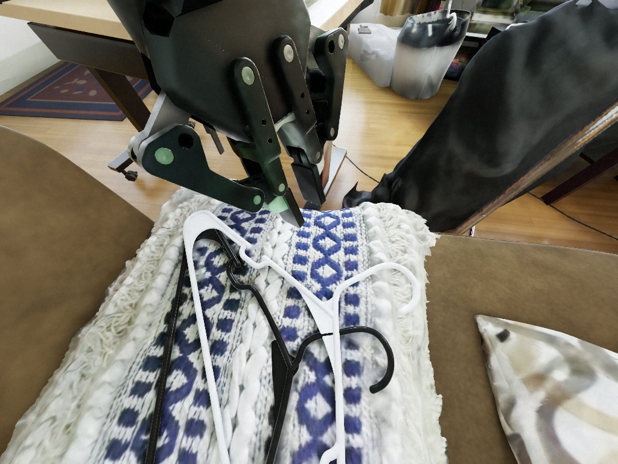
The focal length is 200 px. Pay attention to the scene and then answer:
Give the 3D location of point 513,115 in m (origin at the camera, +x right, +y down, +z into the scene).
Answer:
(0.403, -0.230, 0.394)

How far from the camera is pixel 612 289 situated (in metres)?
0.366

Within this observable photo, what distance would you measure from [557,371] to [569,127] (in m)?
0.496

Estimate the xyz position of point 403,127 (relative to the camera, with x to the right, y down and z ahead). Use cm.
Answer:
(64.9, -71.6, 137.8)

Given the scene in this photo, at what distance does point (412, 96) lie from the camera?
152.3 centimetres

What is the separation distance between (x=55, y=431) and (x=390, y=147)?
151.6 centimetres

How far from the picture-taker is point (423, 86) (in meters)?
1.458

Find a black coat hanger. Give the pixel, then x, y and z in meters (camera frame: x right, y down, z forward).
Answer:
(280,378), at (-0.027, 0.138, 0.189)

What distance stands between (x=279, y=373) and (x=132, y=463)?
142 mm

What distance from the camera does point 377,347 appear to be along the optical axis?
208 millimetres

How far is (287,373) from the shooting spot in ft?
0.621

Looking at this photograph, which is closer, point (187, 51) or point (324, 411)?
point (187, 51)

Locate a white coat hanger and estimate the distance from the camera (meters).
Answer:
[328,315], 0.211 meters

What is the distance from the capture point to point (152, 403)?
0.190 metres

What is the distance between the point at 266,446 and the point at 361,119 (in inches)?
64.99

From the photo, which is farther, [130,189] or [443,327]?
[130,189]

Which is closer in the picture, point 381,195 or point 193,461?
point 193,461

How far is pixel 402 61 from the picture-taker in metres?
1.402

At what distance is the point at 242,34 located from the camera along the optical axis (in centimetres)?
8.1
